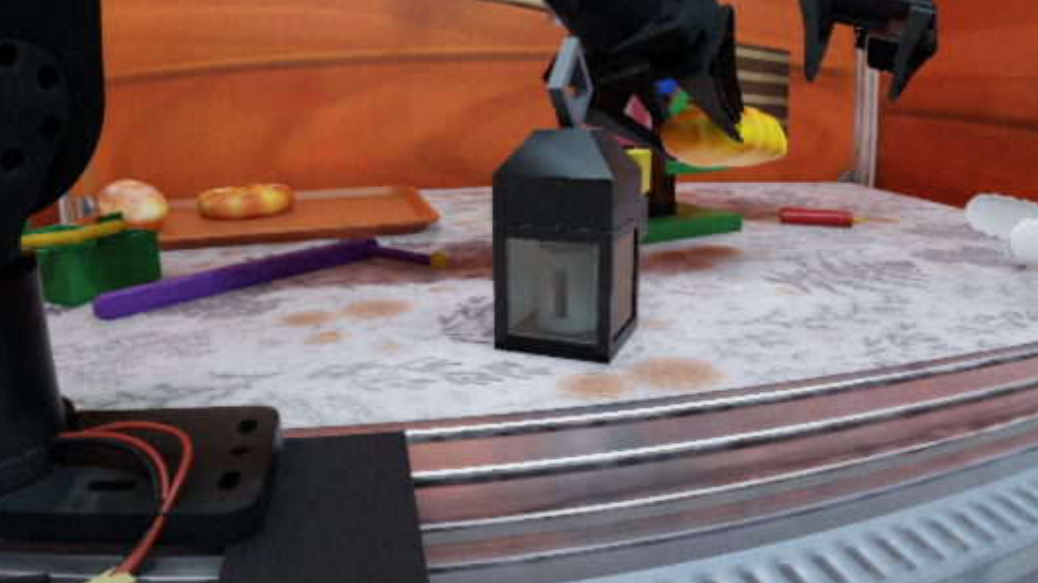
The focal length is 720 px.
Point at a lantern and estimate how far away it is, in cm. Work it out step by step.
Pixel: (581, 275)
Edge pixels: (561, 359), (579, 43)
Apparent span = sqrt((579 - 561)^2 + (359 - 43)^2) = 317 px
Physical span: about 14.5 cm
Distance = focal length * physical span / apparent span = 720 * 14.5 / 317 = 32.9 cm
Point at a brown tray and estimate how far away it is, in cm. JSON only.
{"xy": [332, 216], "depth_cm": 70.9}
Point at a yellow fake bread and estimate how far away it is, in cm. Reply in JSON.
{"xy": [717, 148], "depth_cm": 41.0}
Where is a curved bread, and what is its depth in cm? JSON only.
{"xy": [212, 205], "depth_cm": 68.9}
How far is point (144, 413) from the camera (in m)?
0.222
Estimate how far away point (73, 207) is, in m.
0.876
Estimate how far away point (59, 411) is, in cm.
19.0
